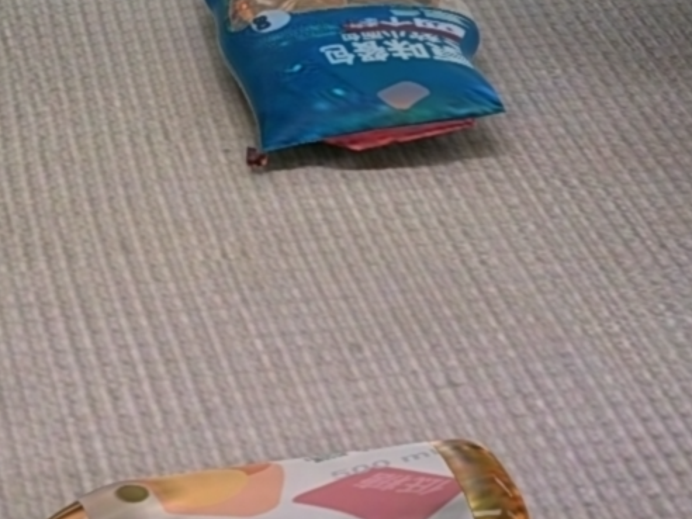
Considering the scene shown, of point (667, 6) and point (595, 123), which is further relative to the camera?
point (667, 6)

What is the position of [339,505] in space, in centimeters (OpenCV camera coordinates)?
(-0.2, 7.6, 74.9)

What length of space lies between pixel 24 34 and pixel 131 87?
7.6 centimetres

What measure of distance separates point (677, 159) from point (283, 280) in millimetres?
215

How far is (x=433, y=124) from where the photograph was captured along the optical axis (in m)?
1.072

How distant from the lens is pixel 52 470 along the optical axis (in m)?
0.862

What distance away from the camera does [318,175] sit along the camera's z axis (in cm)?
106.4

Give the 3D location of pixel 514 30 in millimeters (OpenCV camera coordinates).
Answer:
(83, -114, 1205)

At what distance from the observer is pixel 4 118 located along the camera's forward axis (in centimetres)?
109.1

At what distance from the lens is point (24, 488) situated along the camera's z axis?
2.794 ft

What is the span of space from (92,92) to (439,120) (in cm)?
16.6

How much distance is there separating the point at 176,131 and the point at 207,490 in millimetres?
365

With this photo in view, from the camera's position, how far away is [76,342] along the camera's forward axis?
0.935 meters

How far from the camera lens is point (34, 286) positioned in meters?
0.969

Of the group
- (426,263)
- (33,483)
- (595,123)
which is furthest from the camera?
(595,123)

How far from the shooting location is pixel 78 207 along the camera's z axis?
3.365ft

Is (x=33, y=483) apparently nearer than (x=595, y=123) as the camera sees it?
Yes
